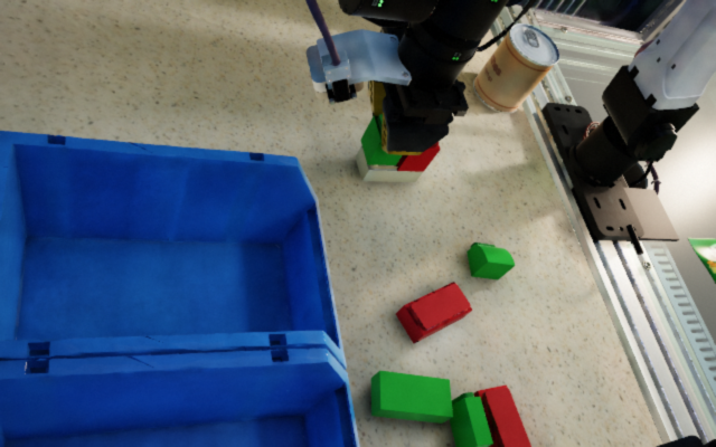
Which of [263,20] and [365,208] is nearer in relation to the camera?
[365,208]

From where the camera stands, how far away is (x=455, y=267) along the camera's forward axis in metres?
0.616

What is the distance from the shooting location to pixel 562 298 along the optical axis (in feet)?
2.121

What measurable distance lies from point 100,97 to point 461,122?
0.402 meters

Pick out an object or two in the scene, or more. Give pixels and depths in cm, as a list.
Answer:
- drink can (515, 75): 72.9 cm
- red toy brick (449, 302): 55.9 cm
- long green toy brick (395, 389): 49.3 cm
- long white toy brick (382, 176): 63.1 cm

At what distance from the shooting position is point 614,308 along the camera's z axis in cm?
67.0

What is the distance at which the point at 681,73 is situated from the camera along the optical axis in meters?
0.587

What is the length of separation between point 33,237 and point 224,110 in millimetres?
222

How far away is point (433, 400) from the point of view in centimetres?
50.1

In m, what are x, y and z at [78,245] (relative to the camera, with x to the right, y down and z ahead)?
(-0.220, 0.017, 0.483)

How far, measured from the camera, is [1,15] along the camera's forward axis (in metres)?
0.577

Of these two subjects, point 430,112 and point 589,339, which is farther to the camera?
point 589,339

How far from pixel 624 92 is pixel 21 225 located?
0.583 m

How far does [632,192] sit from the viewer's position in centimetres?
77.9

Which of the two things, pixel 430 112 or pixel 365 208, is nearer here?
pixel 430 112

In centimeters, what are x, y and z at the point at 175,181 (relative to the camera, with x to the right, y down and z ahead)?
(-13.4, -3.1, 44.9)

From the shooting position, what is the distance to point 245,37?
68.1cm

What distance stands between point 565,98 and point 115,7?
0.577m
